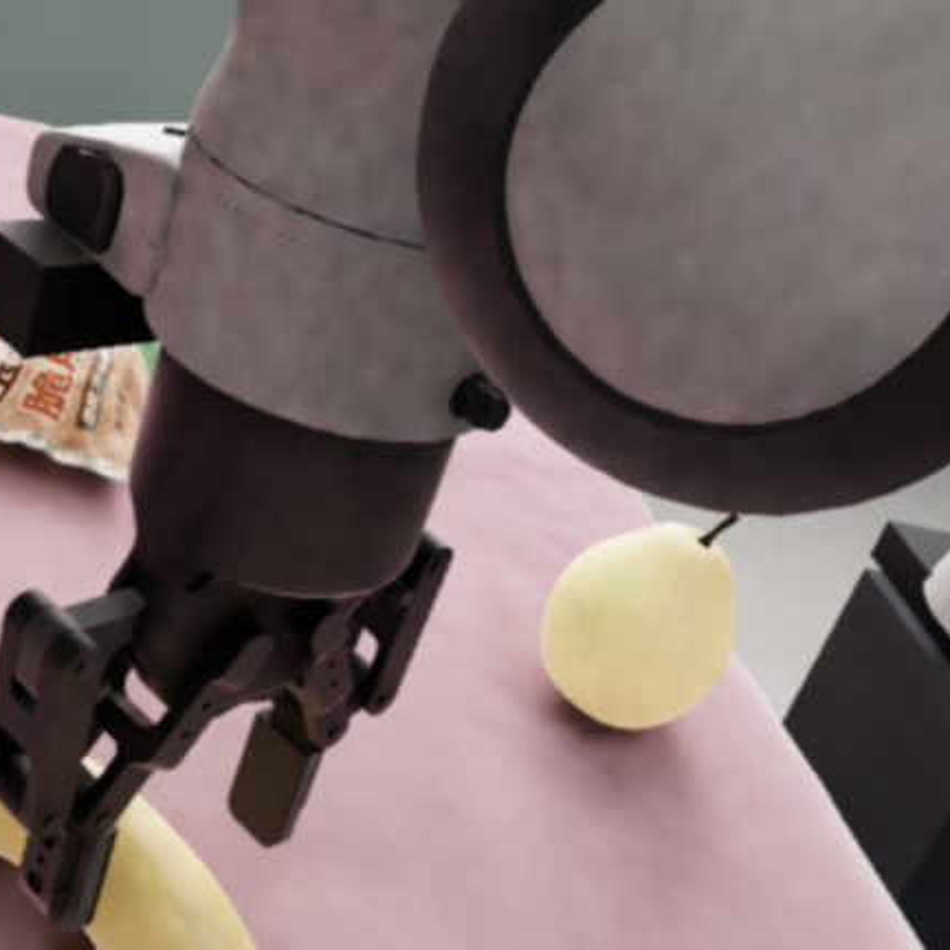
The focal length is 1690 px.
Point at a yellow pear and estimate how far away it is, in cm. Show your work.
Location: (669, 647)
Endpoints: (634, 727), (641, 530)
Size in pixels = √((641 − 634)² + (727 − 530)²) = 197 px
Real size ≈ 7.5 cm
Depth = focal length × real size / size in pixels = 1690 × 7.5 / 197 = 64.3 cm
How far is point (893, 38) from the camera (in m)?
0.214
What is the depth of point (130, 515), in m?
0.694
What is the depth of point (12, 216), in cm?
92.6
